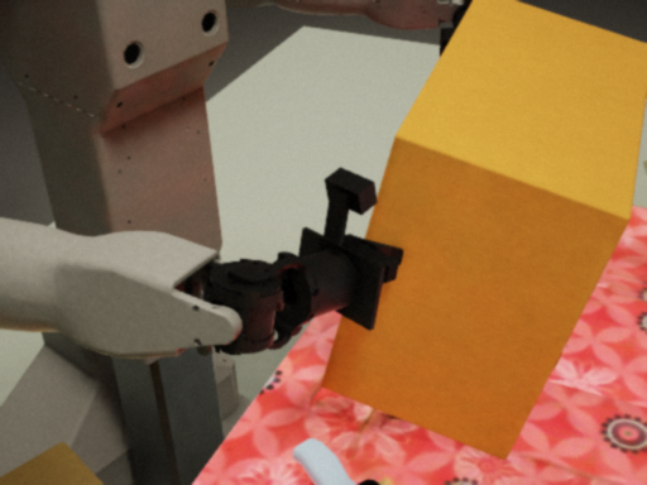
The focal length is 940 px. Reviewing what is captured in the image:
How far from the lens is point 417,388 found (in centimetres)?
105.8

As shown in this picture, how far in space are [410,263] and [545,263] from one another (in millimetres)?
137

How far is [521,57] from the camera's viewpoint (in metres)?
1.072

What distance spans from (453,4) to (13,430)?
104.1 cm

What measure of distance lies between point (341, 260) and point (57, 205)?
1.938 ft

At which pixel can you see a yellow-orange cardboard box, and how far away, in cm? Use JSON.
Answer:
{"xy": [509, 129], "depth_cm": 93.9}

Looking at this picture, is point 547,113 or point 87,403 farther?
point 87,403

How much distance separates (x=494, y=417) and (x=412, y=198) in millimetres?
287

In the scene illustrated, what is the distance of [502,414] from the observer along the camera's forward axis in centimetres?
103.8

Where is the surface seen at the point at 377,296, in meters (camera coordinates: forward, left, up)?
(0.863, -0.049, -0.049)

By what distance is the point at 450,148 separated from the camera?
2.916ft

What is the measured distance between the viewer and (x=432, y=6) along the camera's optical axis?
141.2 centimetres

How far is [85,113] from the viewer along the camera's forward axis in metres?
1.143

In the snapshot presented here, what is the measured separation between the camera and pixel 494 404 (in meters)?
1.034

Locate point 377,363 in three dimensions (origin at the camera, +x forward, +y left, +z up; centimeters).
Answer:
(105.7, -6.1, -13.6)

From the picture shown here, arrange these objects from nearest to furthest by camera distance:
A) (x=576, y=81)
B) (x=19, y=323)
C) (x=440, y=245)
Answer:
(x=19, y=323) → (x=440, y=245) → (x=576, y=81)

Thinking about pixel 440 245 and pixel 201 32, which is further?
pixel 201 32

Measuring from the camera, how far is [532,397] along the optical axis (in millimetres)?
1010
